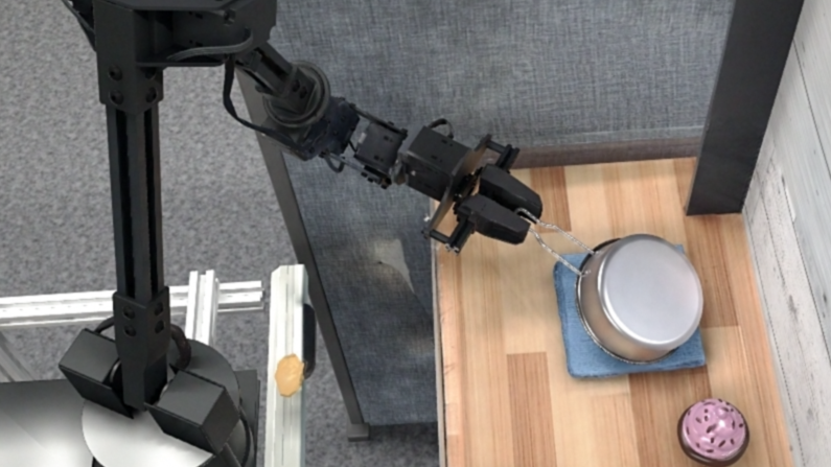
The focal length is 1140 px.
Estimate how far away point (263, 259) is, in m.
1.64
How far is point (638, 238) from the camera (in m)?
0.84
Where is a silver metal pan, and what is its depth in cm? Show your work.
Position in the image: (652, 317)
Edges: (574, 293), (664, 239)
Span in the image = √((664 - 574)² + (293 - 239)²) = 105 px
Physical span ≈ 7.9 cm
Distance = focal length × physical span / span in the image = 1140 × 7.9 / 105 = 85.8 cm
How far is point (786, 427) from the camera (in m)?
0.84
